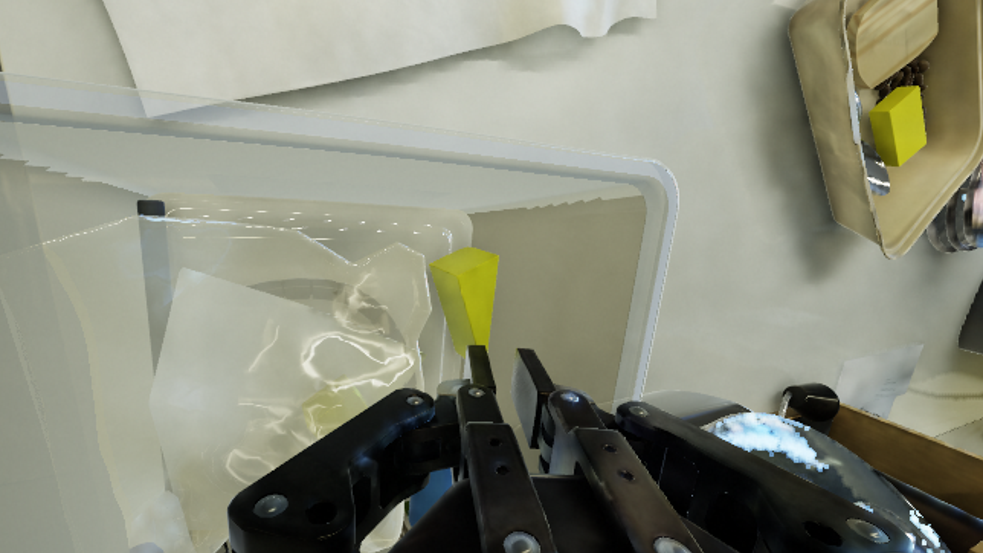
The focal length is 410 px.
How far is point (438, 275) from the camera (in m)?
0.22
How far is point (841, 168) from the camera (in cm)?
31.7
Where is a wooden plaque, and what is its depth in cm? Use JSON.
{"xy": [892, 20], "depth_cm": 29.8}
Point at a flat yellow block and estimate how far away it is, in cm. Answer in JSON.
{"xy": [902, 110], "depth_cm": 32.8}
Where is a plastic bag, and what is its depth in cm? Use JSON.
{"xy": [173, 394], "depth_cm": 16.0}
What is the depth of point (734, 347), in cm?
36.1
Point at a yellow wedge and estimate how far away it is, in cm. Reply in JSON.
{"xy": [466, 294], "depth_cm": 20.2}
